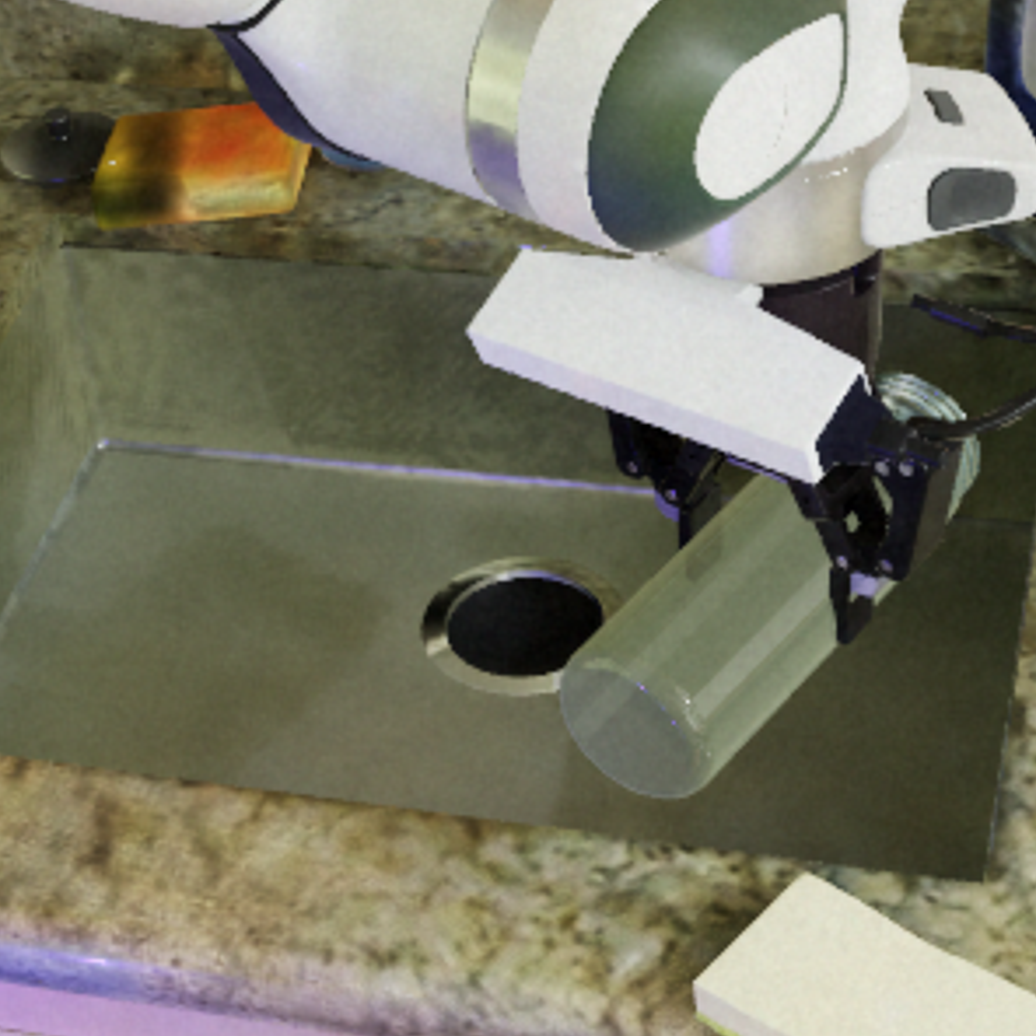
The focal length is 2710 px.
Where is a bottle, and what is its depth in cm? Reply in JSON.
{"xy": [757, 568], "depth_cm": 100.9}
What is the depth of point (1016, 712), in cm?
108.3
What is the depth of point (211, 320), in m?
1.448
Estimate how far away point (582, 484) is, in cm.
145.4
